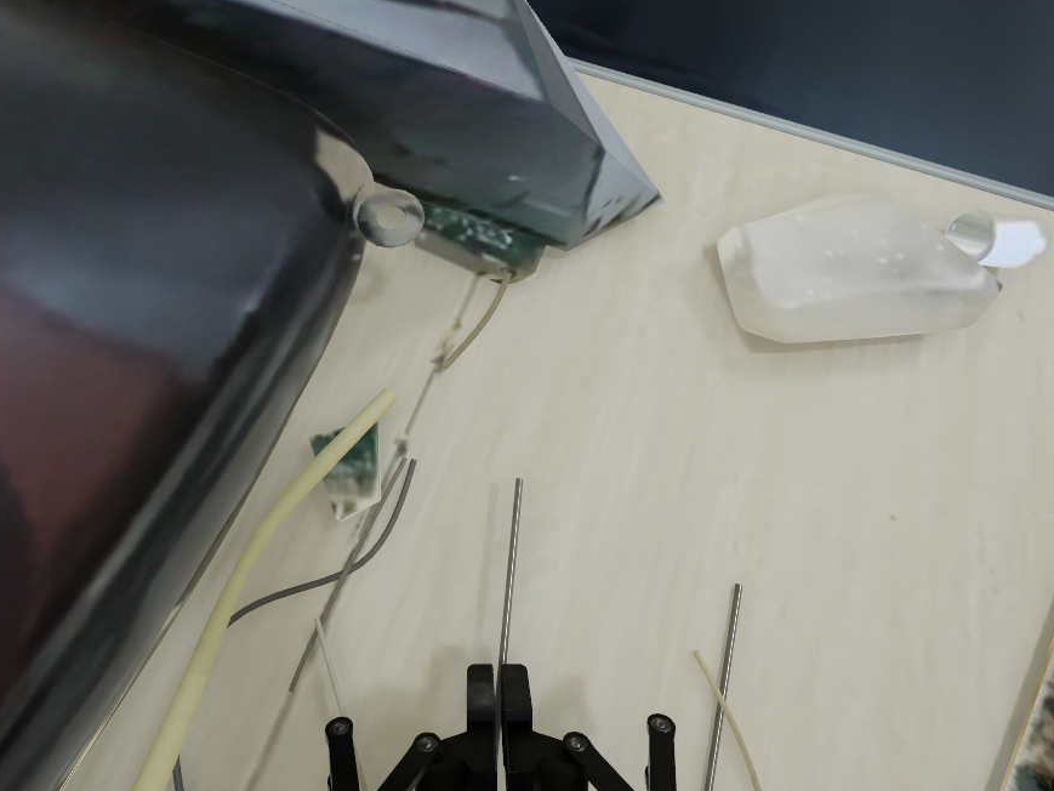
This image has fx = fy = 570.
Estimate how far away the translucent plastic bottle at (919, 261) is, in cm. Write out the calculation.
Real size ≈ 12.5 cm
Opposite edges: (724, 275), (1028, 254)
Size in pixels = √((1028 - 724)² + (275 - 254)²) = 305 px
Distance = focal length · real size / size in pixels = 570 · 12.5 / 305 = 23.4 cm
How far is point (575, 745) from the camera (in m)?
0.14
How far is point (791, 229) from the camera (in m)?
0.24
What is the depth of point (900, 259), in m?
0.24
